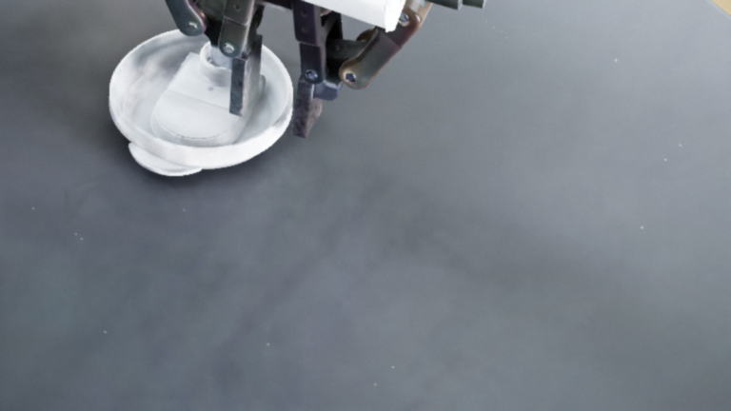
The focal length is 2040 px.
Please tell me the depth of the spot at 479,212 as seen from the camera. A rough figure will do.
Approx. 96 centimeters

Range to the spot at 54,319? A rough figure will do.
Approx. 90 centimeters

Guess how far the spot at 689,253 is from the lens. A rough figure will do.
Approx. 96 centimeters

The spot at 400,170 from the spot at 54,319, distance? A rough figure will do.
Approx. 19 centimeters

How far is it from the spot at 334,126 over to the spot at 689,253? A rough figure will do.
Approx. 18 centimeters

